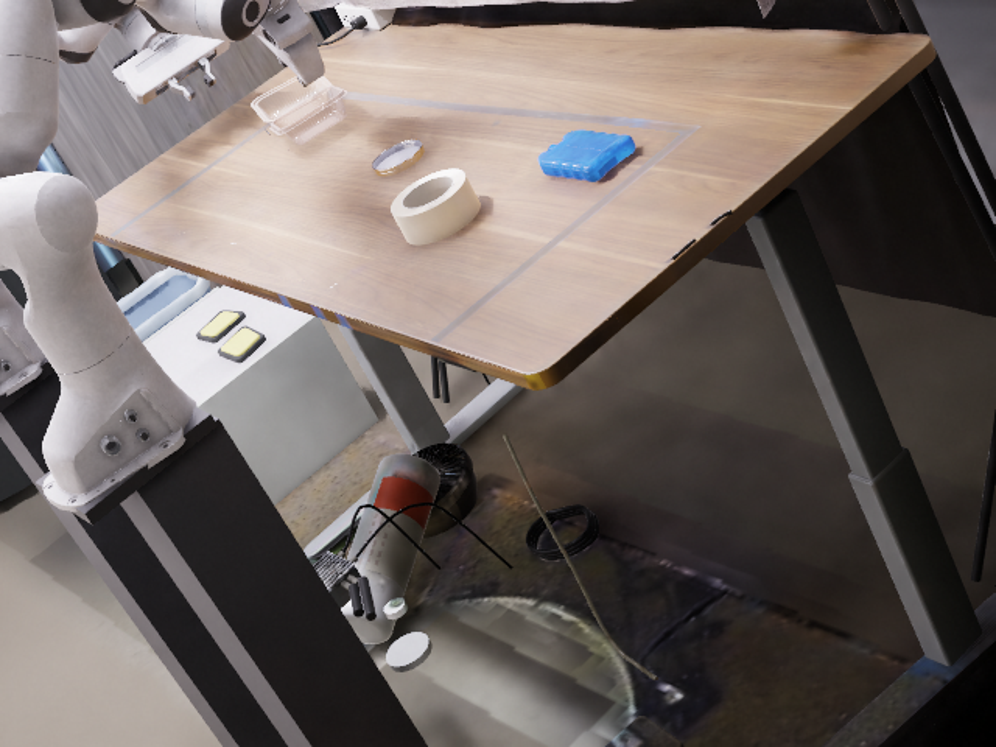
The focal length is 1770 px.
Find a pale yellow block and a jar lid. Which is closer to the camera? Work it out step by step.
Pale yellow block: at (218, 327), depth: about 395.4 cm
Jar lid: at (392, 162), depth: about 274.7 cm
Compare the depths: 274.7 < 395.4
Closer to the camera: jar lid
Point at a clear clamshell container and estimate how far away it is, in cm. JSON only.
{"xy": [308, 106], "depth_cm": 304.5}
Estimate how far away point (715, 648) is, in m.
2.867
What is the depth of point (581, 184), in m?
2.388
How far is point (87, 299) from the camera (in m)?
2.174
